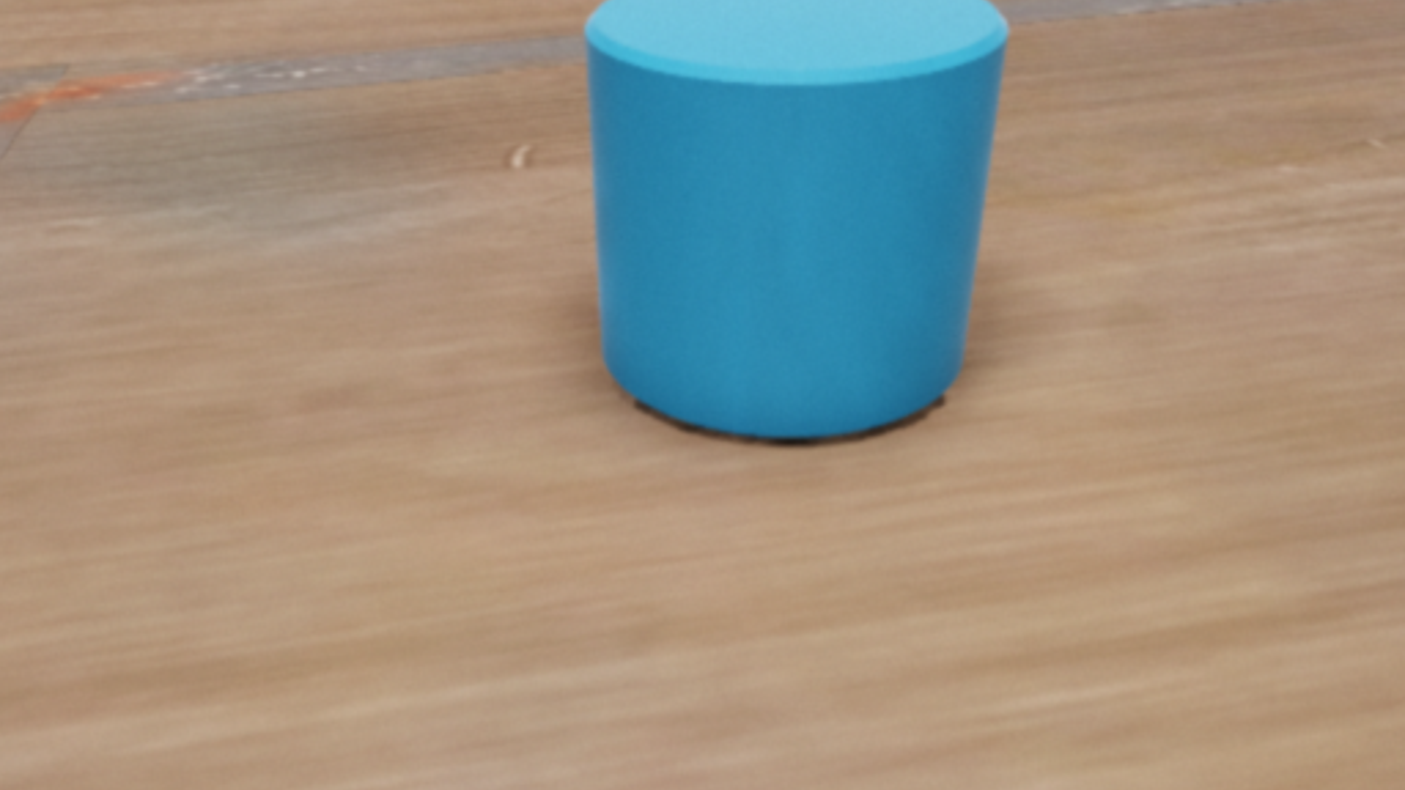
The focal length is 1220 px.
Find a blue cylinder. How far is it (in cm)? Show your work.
Position in the image: (824, 316)
Opposite edges: (593, 202), (984, 202)
Apparent size = 984 - 593 = 391 px
Physical size ≈ 4.0 cm
Distance = focal length × physical size / apparent size = 1220 × 4.0 / 391 = 12.5 cm
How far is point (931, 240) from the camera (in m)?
0.121
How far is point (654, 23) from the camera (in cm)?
12.3
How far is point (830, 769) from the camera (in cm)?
9.3
